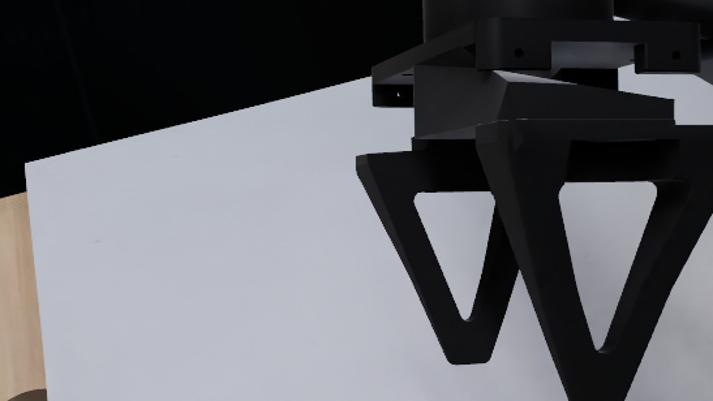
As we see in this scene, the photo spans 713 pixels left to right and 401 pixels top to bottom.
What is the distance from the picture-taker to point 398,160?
38.1 cm

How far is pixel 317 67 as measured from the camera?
180.9 cm

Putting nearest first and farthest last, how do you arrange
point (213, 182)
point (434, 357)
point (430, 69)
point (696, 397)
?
1. point (430, 69)
2. point (696, 397)
3. point (434, 357)
4. point (213, 182)

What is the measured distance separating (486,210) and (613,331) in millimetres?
400

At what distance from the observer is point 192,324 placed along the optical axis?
0.638 m

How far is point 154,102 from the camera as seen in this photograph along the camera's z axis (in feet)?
5.740

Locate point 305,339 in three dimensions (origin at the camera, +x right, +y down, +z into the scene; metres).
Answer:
(-0.028, 0.076, 0.615)

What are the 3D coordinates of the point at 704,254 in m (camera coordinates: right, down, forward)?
(0.195, 0.030, 0.633)

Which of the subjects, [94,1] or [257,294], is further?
[94,1]

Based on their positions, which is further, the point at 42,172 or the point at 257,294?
the point at 42,172

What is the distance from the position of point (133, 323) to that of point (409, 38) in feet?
4.141

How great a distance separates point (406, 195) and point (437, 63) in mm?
76

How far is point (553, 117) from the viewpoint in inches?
10.68

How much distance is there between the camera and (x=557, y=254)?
282 millimetres

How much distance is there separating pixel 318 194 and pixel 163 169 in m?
0.123

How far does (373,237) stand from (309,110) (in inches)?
6.88

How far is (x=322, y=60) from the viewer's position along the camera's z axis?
5.929ft

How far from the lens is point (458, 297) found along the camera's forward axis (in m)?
0.629

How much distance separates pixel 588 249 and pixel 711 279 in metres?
0.071

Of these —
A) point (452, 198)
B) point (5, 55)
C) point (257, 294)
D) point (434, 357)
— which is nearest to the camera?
point (434, 357)

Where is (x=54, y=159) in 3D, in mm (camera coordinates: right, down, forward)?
(-220, -30, 815)

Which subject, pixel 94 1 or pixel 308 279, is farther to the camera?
pixel 94 1

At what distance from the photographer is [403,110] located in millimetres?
812
